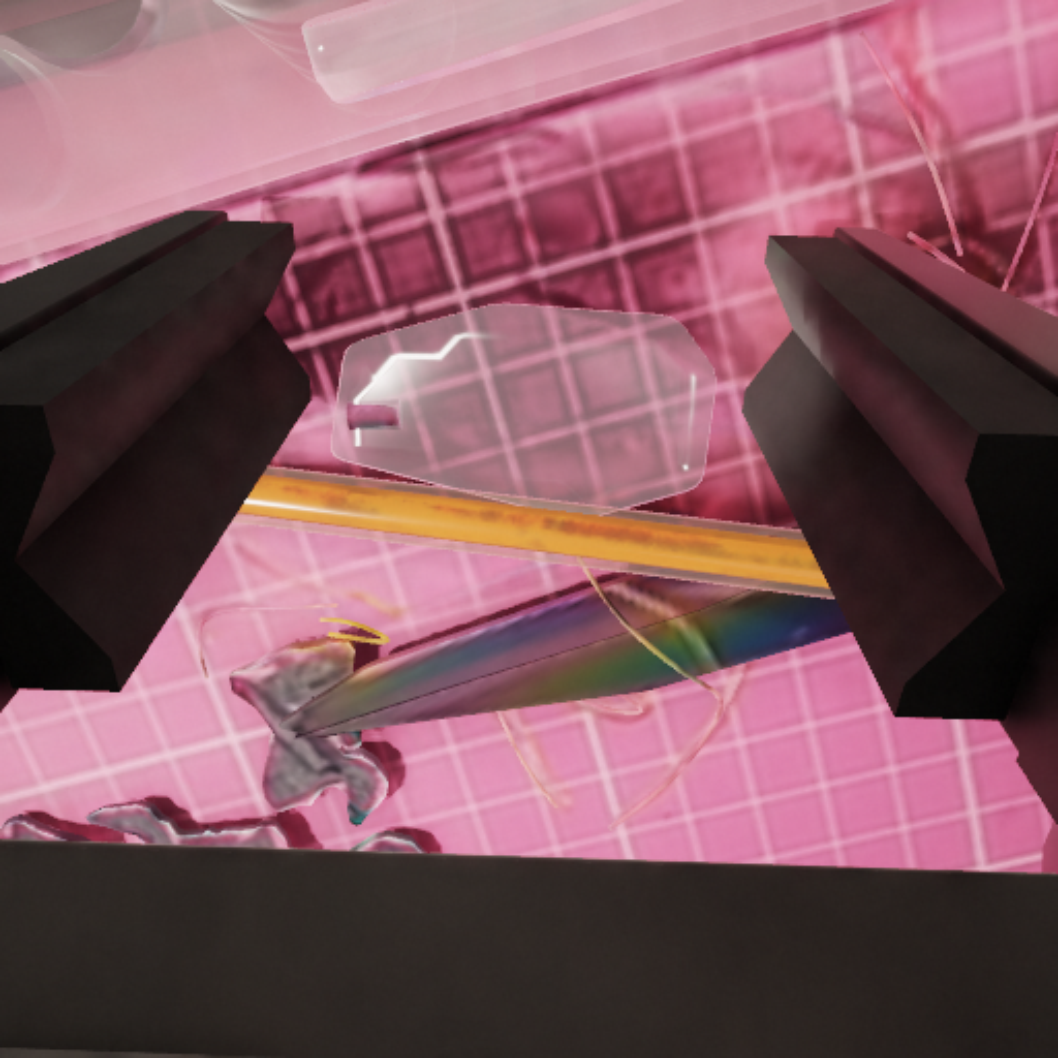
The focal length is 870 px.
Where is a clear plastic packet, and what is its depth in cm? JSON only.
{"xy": [540, 412], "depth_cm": 10.6}
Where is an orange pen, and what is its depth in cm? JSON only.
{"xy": [587, 536], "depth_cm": 10.4}
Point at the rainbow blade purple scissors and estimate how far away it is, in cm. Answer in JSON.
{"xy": [492, 664], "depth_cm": 11.5}
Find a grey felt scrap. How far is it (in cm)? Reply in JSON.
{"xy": [360, 775], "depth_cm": 12.4}
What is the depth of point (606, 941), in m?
0.020
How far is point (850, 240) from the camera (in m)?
0.093
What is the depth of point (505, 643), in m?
0.114
